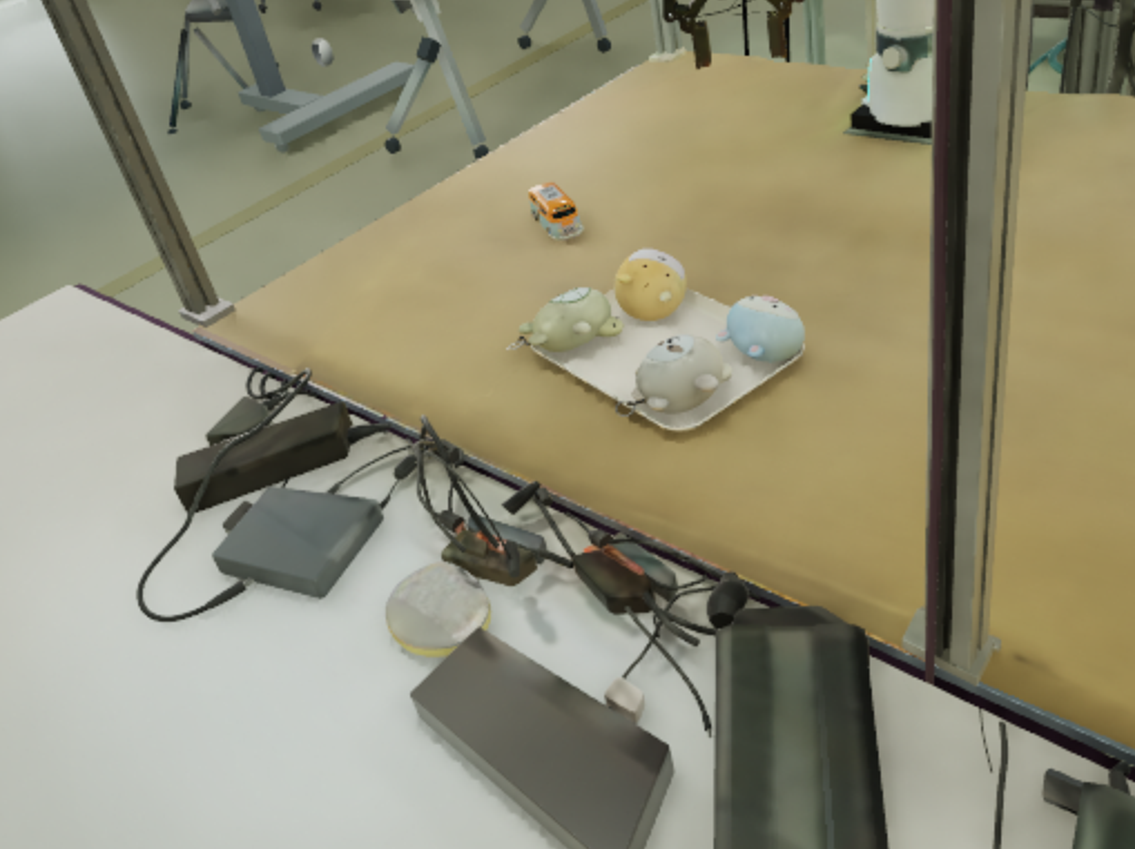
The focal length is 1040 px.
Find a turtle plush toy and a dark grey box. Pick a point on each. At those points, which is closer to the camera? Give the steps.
Turtle plush toy: at (576, 310), depth ≈ 129.2 cm
Dark grey box: at (473, 705), depth ≈ 88.3 cm
Compare the depths: 88.3 < 129.2
Answer: dark grey box
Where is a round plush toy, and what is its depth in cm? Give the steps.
Position in the image: (650, 288)
Opposite edges: (624, 311), (675, 260)
Size in the image = √((675 - 624)² + (311 - 260)²) = 72 px
Real size ≈ 9.2 cm
Depth = focal length · real size / size in the image = 1040 · 9.2 / 72 = 132.9 cm
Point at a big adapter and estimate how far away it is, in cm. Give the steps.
Position in the image: (288, 440)
Opposite edges: (209, 477), (351, 425)
Size in the image = √((351 - 209)² + (477 - 425)²) = 151 px
Real size ≈ 17.4 cm
Depth = focal length · real size / size in the image = 1040 · 17.4 / 151 = 119.8 cm
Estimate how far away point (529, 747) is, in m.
0.839
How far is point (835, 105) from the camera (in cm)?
184.1
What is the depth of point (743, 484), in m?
1.081
